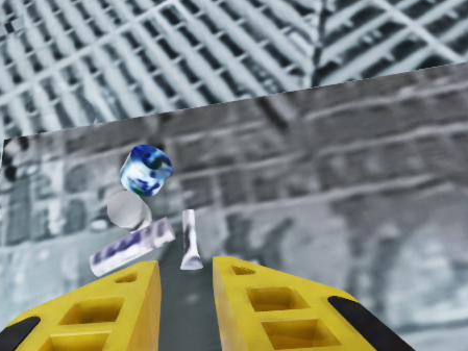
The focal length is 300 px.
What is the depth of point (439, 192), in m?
0.114
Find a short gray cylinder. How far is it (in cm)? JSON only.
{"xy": [120, 205], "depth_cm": 11.3}
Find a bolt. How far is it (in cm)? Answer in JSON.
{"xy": [189, 230], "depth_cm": 11.6}
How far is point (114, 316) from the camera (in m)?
0.070
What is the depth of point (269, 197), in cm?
12.2
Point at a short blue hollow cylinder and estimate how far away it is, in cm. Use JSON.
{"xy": [137, 169], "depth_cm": 11.3}
